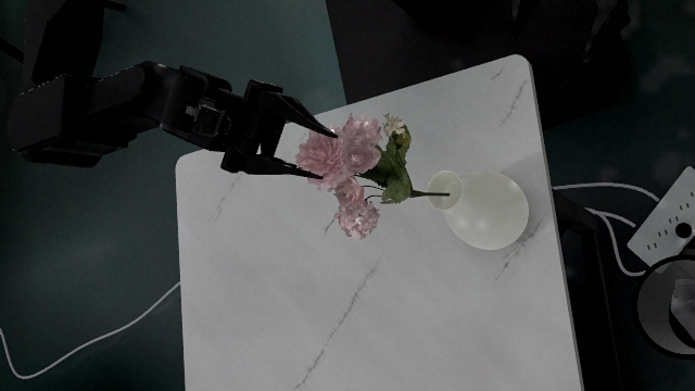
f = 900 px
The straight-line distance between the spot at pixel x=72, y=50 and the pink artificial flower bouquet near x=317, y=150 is 0.48m.
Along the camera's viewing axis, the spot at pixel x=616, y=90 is 1.97m out.
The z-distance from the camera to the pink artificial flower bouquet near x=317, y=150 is 0.95m.
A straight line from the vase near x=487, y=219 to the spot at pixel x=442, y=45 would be 0.87m long.
